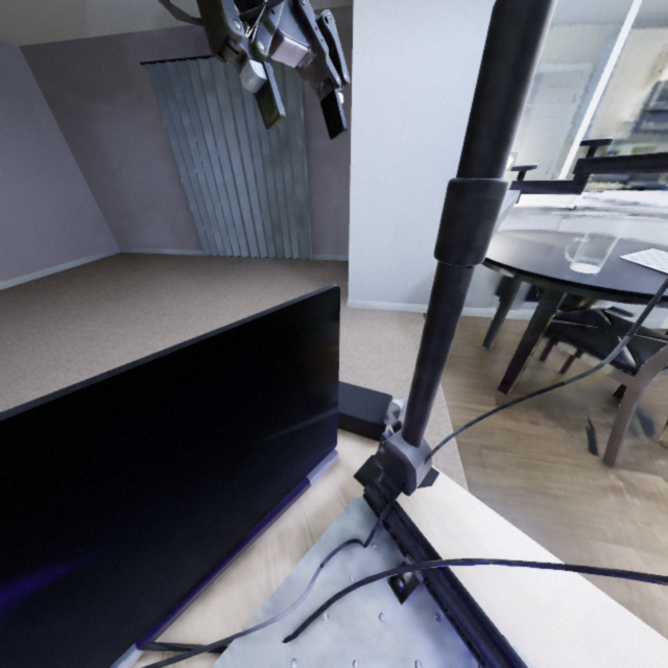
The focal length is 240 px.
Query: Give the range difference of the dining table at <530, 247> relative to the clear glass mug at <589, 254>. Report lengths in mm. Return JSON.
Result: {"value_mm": 375}
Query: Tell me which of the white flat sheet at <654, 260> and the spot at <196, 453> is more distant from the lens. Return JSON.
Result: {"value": "white flat sheet at <654, 260>"}
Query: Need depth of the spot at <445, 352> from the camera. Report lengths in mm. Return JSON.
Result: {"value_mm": 209}
